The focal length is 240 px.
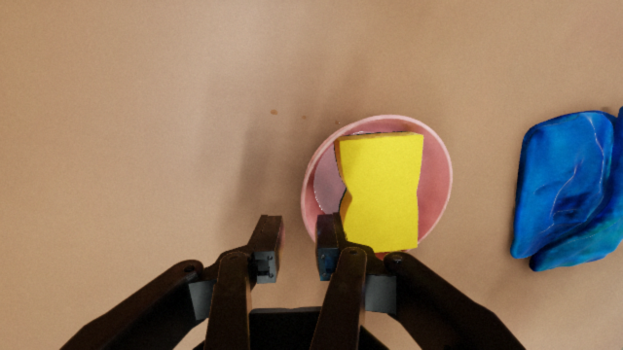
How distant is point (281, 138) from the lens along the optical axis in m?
0.231

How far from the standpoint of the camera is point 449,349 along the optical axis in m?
0.075

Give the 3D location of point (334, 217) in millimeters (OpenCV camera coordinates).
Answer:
(15, 28, 163)

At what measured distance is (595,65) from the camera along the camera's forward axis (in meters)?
0.274

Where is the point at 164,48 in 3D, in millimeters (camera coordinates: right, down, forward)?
(-116, -100, 192)

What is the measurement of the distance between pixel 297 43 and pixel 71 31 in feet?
0.547

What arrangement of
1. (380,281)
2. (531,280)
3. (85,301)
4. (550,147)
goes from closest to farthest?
(380,281) < (85,301) < (550,147) < (531,280)

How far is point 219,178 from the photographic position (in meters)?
0.231

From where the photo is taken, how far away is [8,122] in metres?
0.187

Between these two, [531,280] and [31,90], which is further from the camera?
[531,280]

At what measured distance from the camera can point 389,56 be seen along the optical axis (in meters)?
0.228

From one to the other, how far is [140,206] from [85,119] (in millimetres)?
83

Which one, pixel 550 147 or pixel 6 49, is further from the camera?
pixel 550 147

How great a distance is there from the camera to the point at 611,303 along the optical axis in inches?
16.76

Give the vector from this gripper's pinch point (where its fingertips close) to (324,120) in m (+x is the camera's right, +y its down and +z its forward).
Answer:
(0.020, -0.090, 0.061)

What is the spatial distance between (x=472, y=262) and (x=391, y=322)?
0.137m

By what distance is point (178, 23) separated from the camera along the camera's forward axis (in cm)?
18.9

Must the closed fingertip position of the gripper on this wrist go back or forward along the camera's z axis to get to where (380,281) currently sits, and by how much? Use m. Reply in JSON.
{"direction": "back", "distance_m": 0.069}

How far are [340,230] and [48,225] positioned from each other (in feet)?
0.849

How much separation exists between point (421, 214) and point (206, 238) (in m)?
0.216

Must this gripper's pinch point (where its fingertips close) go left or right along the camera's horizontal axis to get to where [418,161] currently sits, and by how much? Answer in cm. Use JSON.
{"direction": "right", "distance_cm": 9.2}

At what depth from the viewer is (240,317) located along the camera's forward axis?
7.5cm

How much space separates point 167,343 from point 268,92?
0.608 ft

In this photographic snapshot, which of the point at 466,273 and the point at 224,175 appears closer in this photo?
the point at 224,175

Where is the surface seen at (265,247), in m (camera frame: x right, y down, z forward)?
(-0.024, 0.038, 0.129)

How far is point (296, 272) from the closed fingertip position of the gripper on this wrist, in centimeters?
13.1

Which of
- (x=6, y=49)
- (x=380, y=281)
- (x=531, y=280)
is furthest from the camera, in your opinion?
(x=531, y=280)
